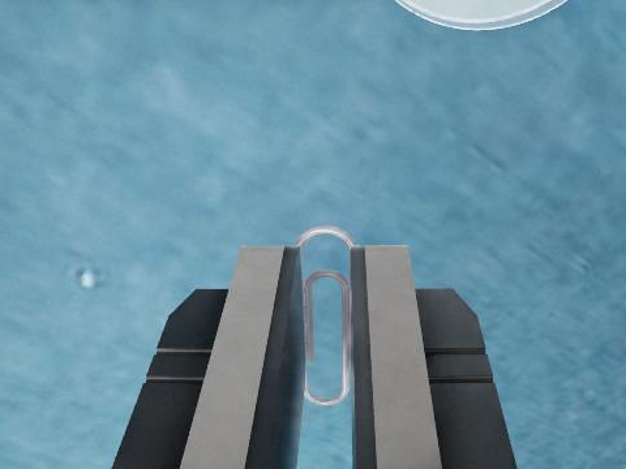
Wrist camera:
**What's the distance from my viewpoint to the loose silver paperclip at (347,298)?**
The depth is 0.089m.

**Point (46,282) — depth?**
The depth is 0.212m.

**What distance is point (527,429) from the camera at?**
Close to 0.238m.

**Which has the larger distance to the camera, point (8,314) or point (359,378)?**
My answer is point (8,314).

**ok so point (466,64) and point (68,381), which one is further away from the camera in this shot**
I'd go with point (68,381).

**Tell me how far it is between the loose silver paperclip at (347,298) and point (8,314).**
It comes to 0.162m.

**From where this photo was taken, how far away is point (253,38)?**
0.171m, roughly.

